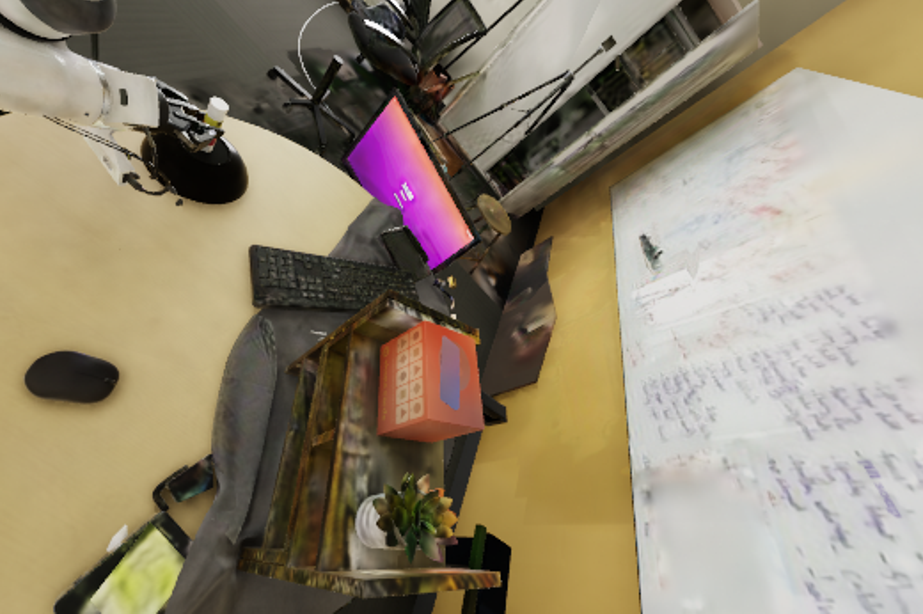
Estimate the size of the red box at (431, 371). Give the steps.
Actual size ≈ 16.0 cm
Opposite edges: (429, 441), (434, 324)
Apparent size = √((434 - 429)² + (441 - 324)²) = 117 px
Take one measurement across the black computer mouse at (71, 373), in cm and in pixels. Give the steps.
Actual size ≈ 6.7 cm
Opposite edges: (68, 402), (75, 351)
Apparent size = √((75 - 68)² + (402 - 351)²) = 51 px
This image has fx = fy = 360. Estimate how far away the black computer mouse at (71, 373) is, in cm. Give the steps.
Distance = focal length · actual size / apparent size = 360 · 6.7 / 51 = 47.3 cm
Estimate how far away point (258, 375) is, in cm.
64.3
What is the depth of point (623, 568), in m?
0.97
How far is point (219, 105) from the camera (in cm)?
64.7
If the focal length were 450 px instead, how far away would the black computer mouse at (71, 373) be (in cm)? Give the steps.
Distance = focal length · actual size / apparent size = 450 · 6.7 / 51 = 59.1 cm
